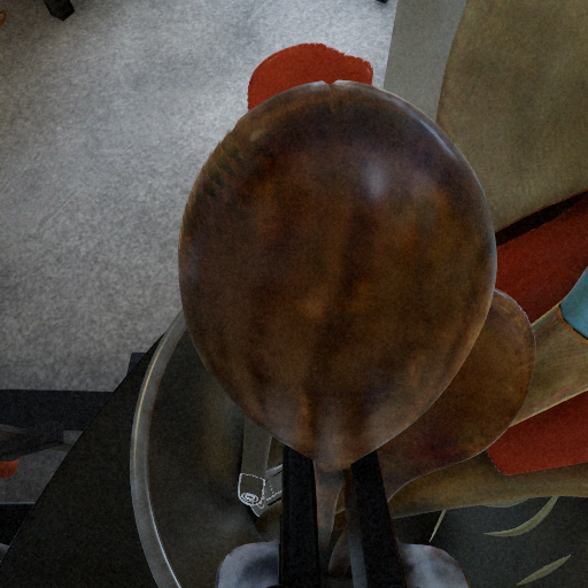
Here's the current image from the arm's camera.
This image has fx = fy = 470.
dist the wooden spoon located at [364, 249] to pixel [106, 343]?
117.1 centimeters.

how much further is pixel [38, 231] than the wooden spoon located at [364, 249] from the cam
120.7 centimeters.

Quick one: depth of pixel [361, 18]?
153.6 centimeters.

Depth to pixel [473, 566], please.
19.2 centimeters.

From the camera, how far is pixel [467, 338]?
6.5 centimeters.

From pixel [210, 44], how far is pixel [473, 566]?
164.5 centimeters.

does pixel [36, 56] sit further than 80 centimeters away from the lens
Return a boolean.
True

